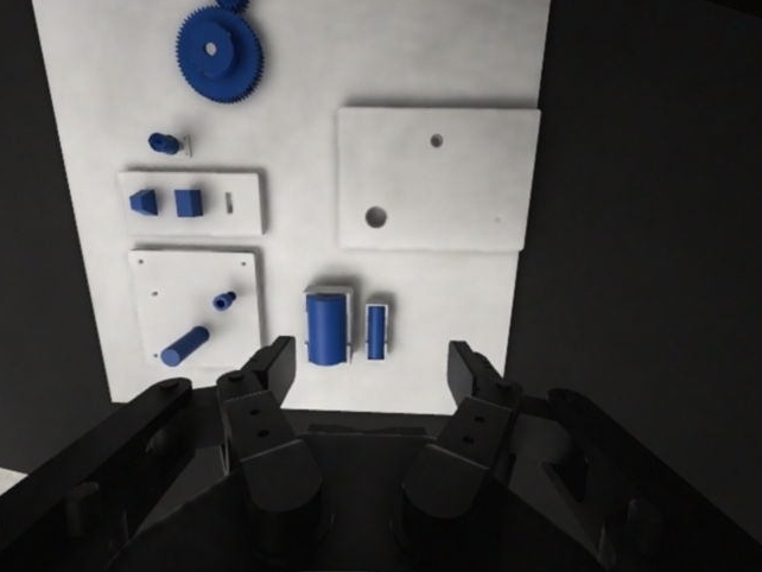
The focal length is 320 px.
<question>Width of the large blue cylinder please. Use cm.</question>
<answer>3.1 centimetres</answer>
